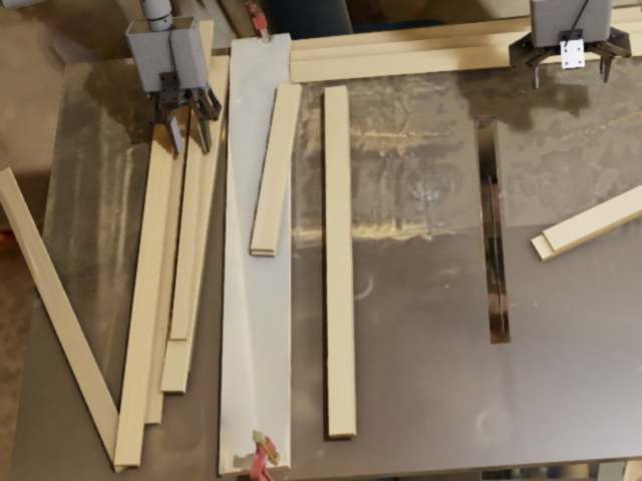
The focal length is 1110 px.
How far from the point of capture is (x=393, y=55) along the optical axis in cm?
169.4

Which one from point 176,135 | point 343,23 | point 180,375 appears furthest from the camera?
point 343,23

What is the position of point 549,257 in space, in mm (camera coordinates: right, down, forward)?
(313, 23, 1516)

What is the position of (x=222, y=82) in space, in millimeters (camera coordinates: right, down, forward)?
(-155, -248, 1735)

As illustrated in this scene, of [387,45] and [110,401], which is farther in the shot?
[387,45]

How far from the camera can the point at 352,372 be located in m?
1.472

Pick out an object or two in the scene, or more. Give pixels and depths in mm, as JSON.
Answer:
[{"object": "long tan wood strip", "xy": [312, 73], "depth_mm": 1716}]

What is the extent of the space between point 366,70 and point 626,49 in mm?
438

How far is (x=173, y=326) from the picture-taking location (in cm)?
154.9

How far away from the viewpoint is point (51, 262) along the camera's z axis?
166.6 cm

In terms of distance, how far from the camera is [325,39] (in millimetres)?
1746

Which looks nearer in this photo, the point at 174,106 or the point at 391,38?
the point at 174,106

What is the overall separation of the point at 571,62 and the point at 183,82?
552mm

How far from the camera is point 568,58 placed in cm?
136.1

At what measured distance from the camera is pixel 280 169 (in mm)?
1621

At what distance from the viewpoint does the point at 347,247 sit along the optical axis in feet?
5.099

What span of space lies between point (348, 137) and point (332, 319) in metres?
0.302

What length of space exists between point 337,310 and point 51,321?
42.7 centimetres
